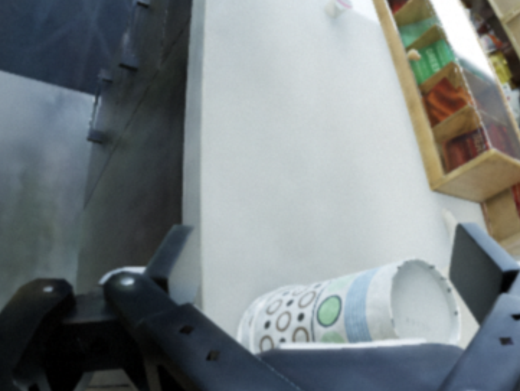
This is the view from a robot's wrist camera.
Q: The wooden tea box at (458, 165): still ahead of the fingertips after they advance 200 mm in the direction they face? True or false?
A: true
Q: Along the approach direction, how far must the gripper still advance to reach the point at (265, 139)? Reply in plain English.
A: Along the tool axis, the point at (265, 139) sits beyond the tool tip by 243 mm.
Q: Forward gap along the tool axis between gripper tips and the point at (380, 269)? Reply in plain English.
A: Along the gripper's pointing direction, the point at (380, 269) lies ahead of the fingertips by 66 mm.
